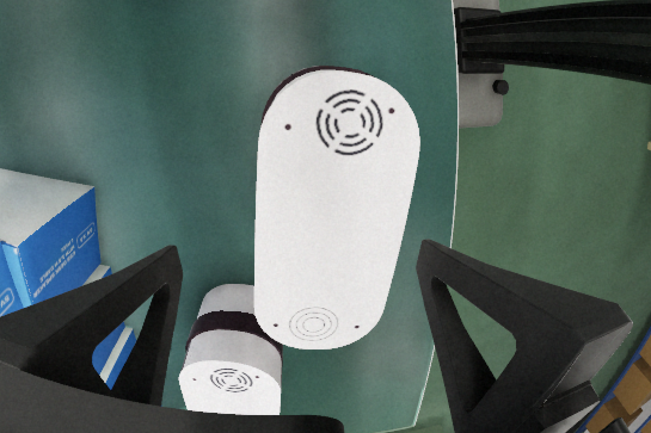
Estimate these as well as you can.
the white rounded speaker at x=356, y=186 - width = 78 millimeters
